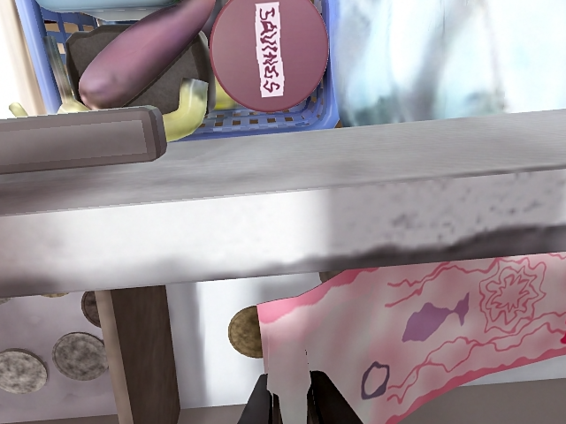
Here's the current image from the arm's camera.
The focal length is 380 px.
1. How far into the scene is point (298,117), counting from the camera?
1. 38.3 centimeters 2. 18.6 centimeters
1
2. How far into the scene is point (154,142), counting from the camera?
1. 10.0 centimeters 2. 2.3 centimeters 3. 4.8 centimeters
1
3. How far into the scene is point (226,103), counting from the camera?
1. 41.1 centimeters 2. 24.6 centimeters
1
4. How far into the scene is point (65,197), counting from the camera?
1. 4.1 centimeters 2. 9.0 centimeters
2
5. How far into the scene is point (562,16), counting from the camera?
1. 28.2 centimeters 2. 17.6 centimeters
2
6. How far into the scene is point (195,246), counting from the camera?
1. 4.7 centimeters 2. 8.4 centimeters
2
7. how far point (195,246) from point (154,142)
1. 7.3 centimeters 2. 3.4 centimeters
2
